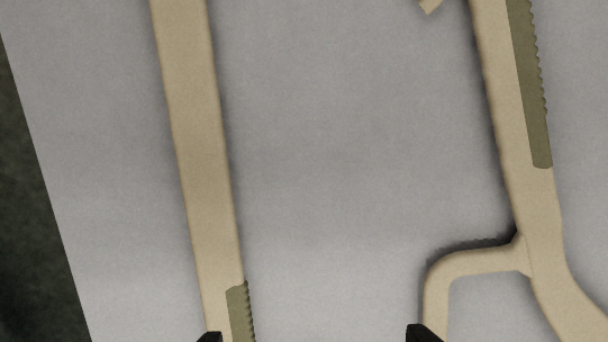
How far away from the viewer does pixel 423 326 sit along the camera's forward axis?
0.109m

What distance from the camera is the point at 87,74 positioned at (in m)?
0.138

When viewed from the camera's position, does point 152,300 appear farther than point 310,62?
Yes

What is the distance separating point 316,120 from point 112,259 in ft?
0.206

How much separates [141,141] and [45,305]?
0.893 meters

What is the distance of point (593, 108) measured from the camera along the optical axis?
0.145m

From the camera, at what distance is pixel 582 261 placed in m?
0.162

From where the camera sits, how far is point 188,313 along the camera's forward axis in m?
0.166

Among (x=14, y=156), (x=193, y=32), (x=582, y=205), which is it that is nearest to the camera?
(x=193, y=32)

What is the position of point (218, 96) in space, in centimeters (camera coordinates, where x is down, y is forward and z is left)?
(-1.6, 13.8, 1.9)

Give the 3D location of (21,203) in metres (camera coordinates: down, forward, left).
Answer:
(0.044, 0.866, 0.391)

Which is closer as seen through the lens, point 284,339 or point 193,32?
point 193,32

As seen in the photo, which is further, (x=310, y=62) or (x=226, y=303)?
(x=226, y=303)

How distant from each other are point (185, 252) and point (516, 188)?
82 millimetres

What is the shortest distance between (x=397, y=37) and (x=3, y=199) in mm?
849

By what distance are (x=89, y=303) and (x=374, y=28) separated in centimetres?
10.1

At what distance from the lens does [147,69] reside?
0.453ft

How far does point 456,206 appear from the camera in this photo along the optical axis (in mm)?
154

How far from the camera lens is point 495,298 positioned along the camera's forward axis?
16.6 cm

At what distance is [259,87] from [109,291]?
0.223 feet

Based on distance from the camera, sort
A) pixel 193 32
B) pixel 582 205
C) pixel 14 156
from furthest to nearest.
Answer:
pixel 14 156 → pixel 582 205 → pixel 193 32

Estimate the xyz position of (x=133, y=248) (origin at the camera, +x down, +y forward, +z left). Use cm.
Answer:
(1.9, 15.7, 4.3)

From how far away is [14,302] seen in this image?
36.81 inches
